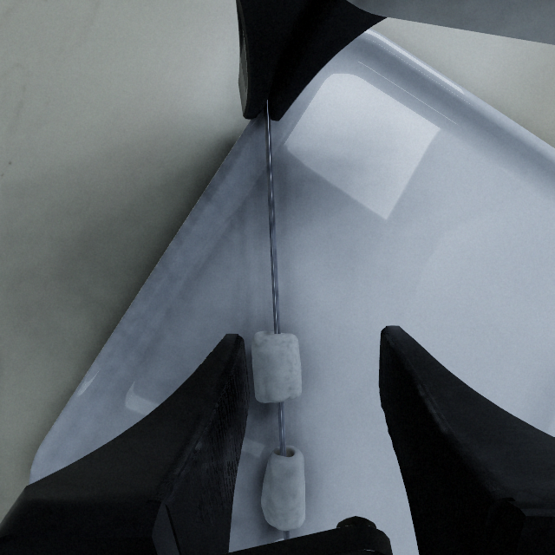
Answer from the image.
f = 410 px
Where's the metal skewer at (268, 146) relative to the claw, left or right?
left
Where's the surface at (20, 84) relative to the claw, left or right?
left
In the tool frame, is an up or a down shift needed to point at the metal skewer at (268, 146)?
up
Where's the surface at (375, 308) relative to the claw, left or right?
right
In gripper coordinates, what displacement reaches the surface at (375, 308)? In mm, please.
right: 32 millimeters / down: 19 millimeters / forward: 63 millimeters
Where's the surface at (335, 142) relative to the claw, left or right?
right
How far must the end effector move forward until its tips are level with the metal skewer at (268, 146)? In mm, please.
about 66 millimeters
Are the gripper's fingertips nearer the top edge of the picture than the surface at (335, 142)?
nope
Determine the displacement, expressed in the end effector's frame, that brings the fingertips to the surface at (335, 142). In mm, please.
right: 13 millimeters / up: 48 millimeters / forward: 101 millimeters
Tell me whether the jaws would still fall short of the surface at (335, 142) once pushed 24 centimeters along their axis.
nope
